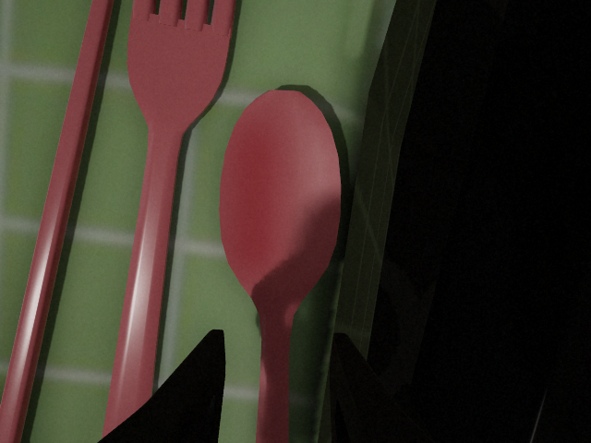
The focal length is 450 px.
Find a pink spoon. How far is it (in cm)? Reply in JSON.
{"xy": [276, 140], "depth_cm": 11.8}
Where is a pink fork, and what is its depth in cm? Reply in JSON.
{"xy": [173, 95], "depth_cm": 11.7}
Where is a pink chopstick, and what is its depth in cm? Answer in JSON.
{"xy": [10, 401], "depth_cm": 12.5}
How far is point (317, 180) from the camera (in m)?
0.12
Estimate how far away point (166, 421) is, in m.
0.07
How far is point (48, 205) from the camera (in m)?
0.12
